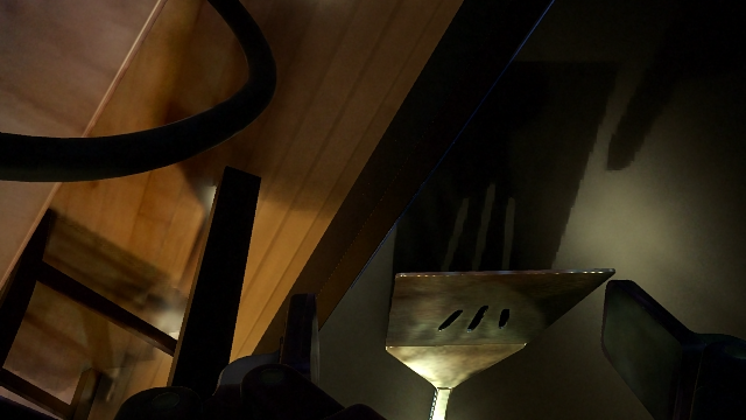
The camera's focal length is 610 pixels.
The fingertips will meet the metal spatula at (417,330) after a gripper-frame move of 0.3 inches to the left, 0.9 inches down and 1.1 inches forward.
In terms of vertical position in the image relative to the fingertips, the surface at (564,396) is further down.
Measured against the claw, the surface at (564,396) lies right.
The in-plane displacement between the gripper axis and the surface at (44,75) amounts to 4.4 inches to the left and 2.4 inches up.
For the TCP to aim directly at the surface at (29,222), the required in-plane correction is 5.3 inches to the left and 0.5 inches up.
